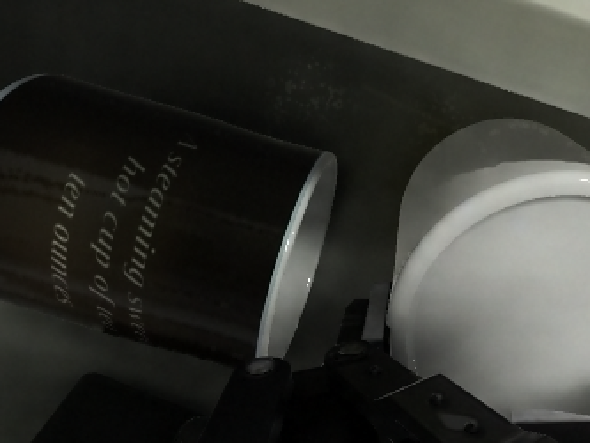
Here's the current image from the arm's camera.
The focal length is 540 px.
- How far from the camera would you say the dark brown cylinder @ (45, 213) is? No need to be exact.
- 0.18 m.
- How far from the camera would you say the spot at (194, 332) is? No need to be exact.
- 0.18 m.
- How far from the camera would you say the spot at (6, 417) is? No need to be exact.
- 0.32 m.
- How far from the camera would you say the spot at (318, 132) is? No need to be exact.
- 0.24 m.
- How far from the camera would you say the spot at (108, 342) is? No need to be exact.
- 0.29 m.
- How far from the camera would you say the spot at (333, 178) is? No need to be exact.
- 0.23 m.
